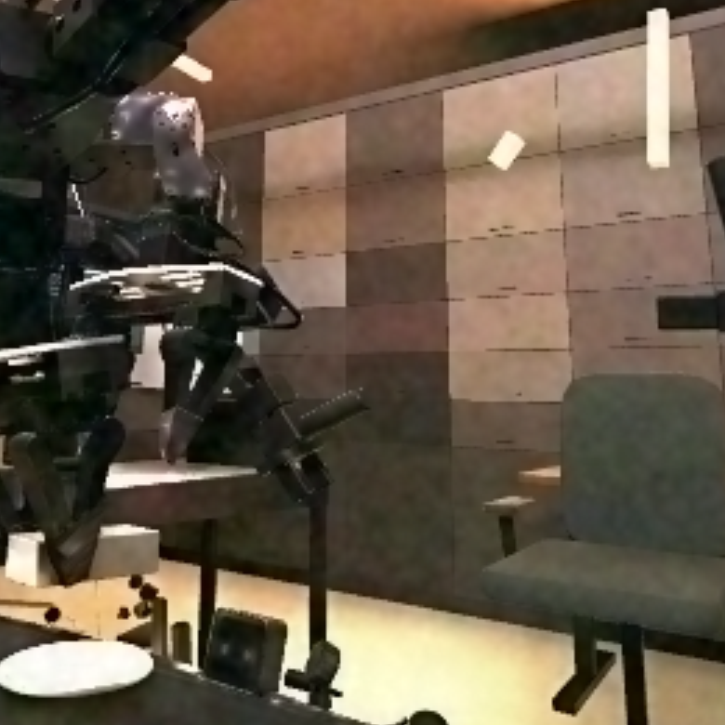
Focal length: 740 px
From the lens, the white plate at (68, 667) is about 512 mm away.
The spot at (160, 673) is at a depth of 522 mm.
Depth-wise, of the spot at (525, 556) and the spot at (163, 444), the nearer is the spot at (163, 444).
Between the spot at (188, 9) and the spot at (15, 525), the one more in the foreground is the spot at (188, 9).
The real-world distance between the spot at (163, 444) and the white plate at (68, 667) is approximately 189 mm.
